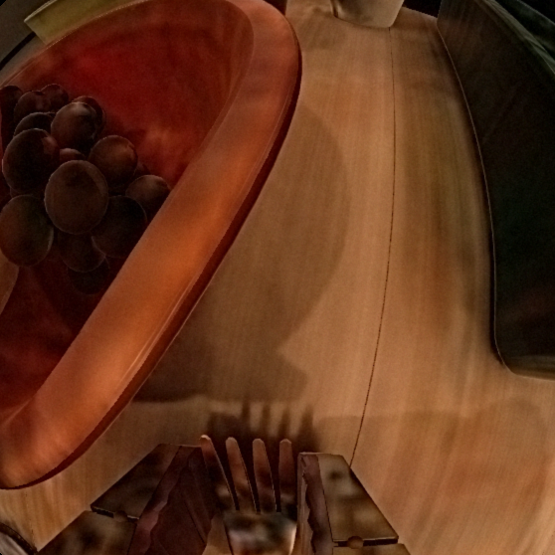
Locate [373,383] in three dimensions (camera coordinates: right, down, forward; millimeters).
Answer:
(32, 36, 85)

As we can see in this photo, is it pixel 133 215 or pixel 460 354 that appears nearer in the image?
pixel 133 215

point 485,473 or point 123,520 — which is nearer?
point 123,520

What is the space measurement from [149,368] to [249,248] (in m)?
0.077

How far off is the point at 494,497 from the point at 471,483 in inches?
0.81

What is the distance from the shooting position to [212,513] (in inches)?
2.53

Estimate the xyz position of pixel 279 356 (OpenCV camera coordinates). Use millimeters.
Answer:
(1, 26, 89)

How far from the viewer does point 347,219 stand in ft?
0.332

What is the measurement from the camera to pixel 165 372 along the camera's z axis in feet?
0.292

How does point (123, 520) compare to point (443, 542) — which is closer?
point (123, 520)

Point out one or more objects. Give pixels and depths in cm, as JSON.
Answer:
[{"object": "dark grapes", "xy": [45, 136], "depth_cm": 4.1}, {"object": "metal utensil", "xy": [271, 530], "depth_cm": 6.8}]

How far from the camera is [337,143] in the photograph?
4.40 inches

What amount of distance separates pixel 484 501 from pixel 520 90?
0.173 m

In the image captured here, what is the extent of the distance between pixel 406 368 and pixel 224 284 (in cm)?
7.1

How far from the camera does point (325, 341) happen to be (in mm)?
89

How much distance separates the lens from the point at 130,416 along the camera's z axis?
0.085 m

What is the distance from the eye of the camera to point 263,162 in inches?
1.19

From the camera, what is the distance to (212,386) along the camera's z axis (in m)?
0.087
